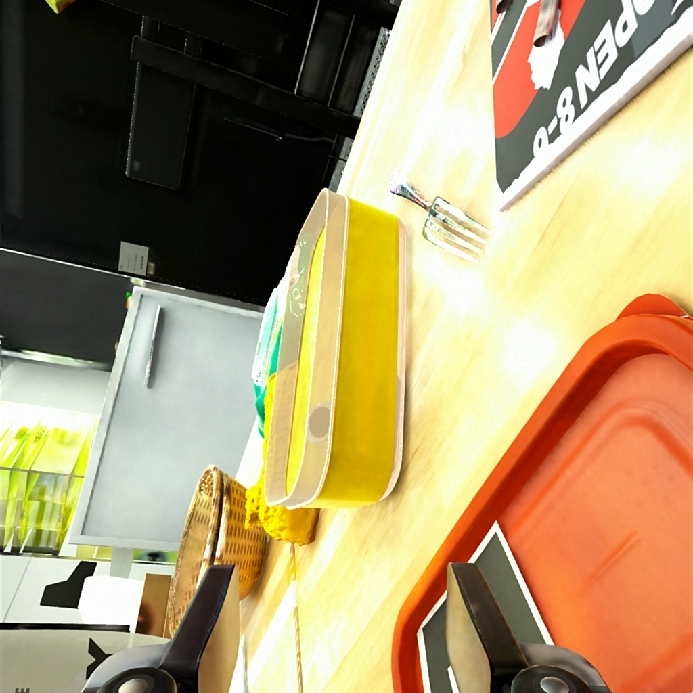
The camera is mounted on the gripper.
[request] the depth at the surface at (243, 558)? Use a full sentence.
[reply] Measured from the camera, the surface at (243, 558) is 62.5 centimetres away.
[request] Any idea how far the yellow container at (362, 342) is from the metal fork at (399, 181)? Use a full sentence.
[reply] The distance of the yellow container at (362, 342) from the metal fork at (399, 181) is about 17.2 centimetres.
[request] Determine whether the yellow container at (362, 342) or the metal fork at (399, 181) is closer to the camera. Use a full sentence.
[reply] Looking at the yellow container at (362, 342) and the metal fork at (399, 181), the camera sits closer to the yellow container.
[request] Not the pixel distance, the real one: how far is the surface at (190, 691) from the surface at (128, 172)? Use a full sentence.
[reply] Measured point to point, the surface at (190, 691) and the surface at (128, 172) are 150.6 centimetres apart.
